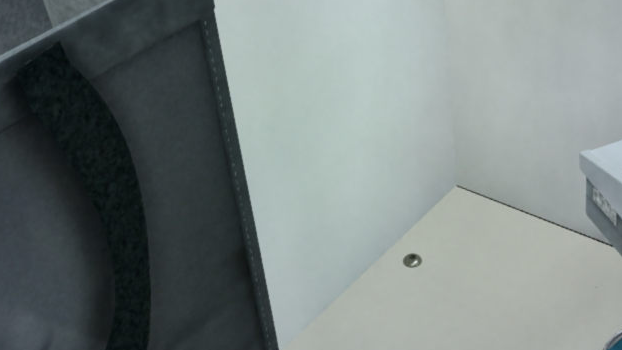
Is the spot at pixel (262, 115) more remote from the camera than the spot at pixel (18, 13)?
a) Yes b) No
a
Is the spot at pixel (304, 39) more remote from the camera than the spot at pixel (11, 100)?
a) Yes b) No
a
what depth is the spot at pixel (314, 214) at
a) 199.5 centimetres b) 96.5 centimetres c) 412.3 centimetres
b
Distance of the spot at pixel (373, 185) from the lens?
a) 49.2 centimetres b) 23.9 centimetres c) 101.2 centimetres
c
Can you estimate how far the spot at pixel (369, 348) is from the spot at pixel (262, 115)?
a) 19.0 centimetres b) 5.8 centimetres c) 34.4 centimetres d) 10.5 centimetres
a
